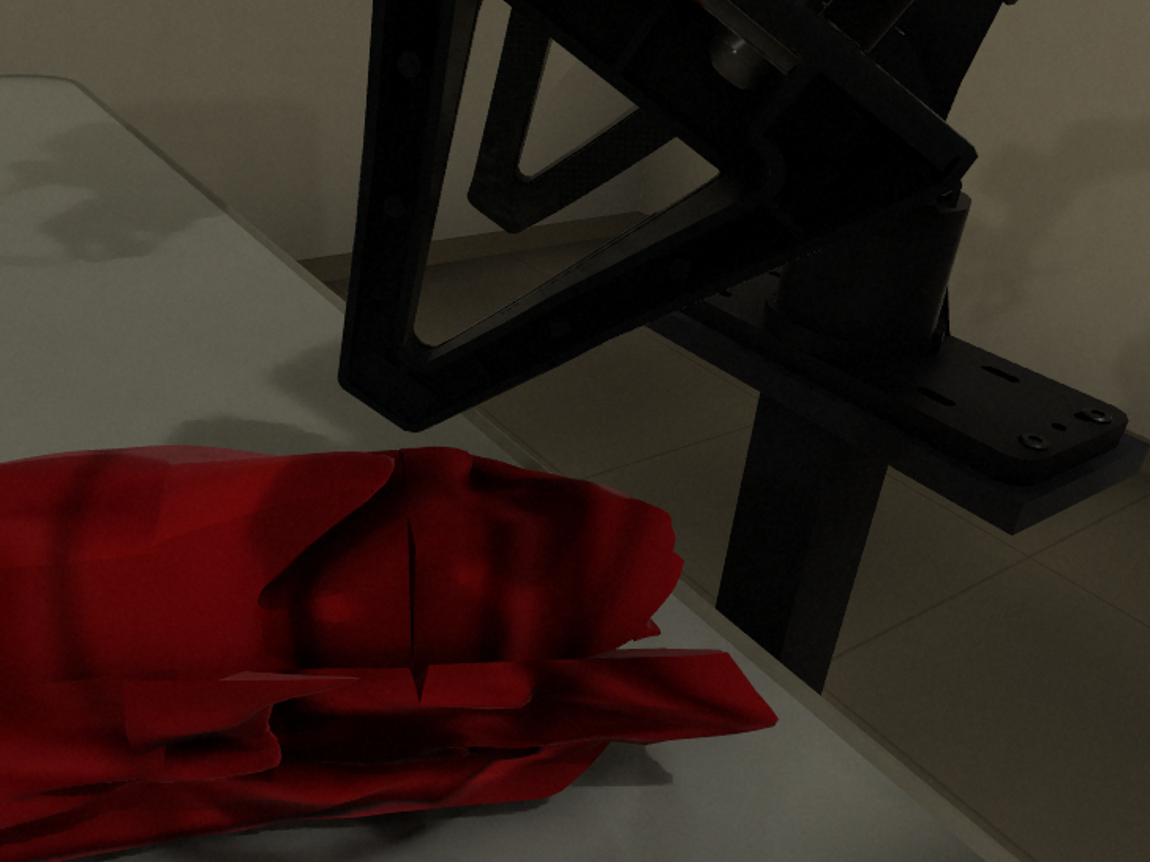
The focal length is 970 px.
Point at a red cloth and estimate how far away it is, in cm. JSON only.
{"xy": [71, 725], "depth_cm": 20.5}
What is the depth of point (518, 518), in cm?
26.1
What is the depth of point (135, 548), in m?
0.230
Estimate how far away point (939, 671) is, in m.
1.494
